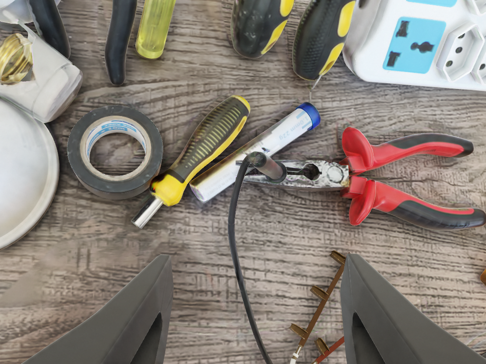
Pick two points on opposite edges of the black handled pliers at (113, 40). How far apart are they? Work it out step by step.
True span: about 1.2 cm
Opposite edges: (106, 39), (128, 42)
Span in the image = sqrt((128 - 106)^2 + (42 - 39)^2) = 22 px
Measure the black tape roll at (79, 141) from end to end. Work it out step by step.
True span: about 4.9 cm
Opposite edges: (67, 152), (162, 152)
Span in the image = 162 - 67 = 95 px
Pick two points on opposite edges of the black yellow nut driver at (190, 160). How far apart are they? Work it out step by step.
True span: about 9.6 cm
Opposite edges: (134, 225), (245, 99)
Span in the image = sqrt((245 - 134)^2 + (225 - 99)^2) = 168 px
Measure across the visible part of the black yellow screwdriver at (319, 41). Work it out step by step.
True span: about 3.0 cm
Opposite edges: (295, 33), (342, 49)
Span in the image = sqrt((342 - 295)^2 + (49 - 33)^2) = 50 px
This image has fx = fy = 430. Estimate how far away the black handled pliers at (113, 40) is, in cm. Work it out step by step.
Depth = focal length * true span / span in the image = 430 * 1.2 / 22 = 23.5 cm
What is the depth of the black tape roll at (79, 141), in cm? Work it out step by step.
Depth = focal length * true span / span in the image = 430 * 4.9 / 95 = 22.2 cm
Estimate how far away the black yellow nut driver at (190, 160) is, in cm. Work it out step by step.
Depth = focal length * true span / span in the image = 430 * 9.6 / 168 = 24.6 cm
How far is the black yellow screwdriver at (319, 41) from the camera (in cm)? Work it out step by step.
Depth = focal length * true span / span in the image = 430 * 3.0 / 50 = 25.8 cm
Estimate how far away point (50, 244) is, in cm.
23.1
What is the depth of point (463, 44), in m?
0.28
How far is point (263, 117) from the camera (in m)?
0.28
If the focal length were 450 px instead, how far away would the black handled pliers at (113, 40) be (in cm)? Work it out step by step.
Depth = focal length * true span / span in the image = 450 * 1.2 / 22 = 24.5 cm
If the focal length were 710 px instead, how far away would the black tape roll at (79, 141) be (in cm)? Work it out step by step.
Depth = focal length * true span / span in the image = 710 * 4.9 / 95 = 36.6 cm
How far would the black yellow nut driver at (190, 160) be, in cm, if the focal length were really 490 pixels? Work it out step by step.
Depth = focal length * true span / span in the image = 490 * 9.6 / 168 = 28.0 cm
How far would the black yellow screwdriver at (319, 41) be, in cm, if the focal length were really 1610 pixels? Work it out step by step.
Depth = focal length * true span / span in the image = 1610 * 3.0 / 50 = 96.6 cm
